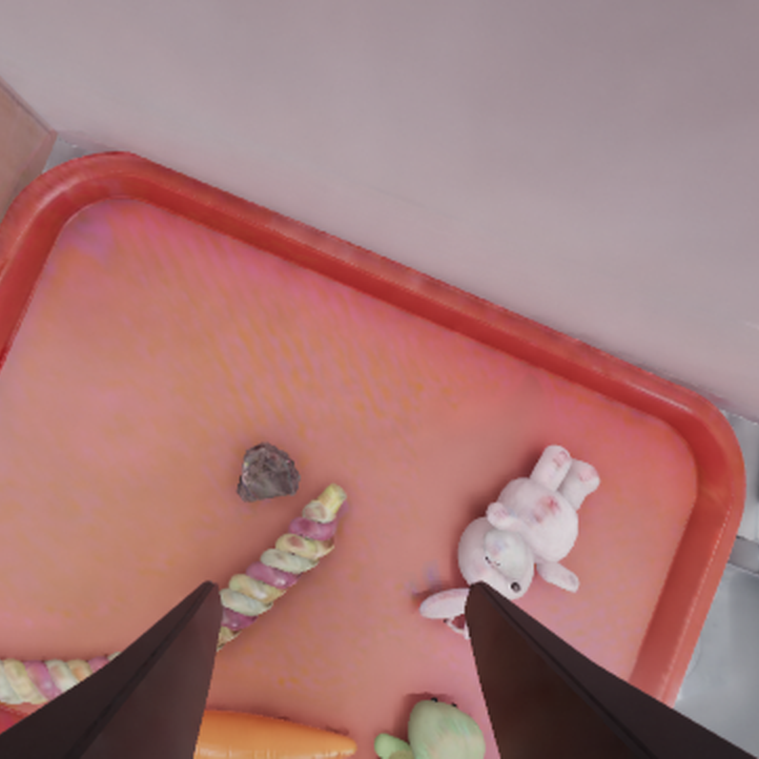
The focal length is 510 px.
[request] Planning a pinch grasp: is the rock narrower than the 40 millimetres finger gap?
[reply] Yes
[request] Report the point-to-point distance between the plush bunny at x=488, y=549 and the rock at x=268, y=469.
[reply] Approx. 111 millimetres
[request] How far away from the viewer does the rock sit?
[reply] Approx. 236 millimetres
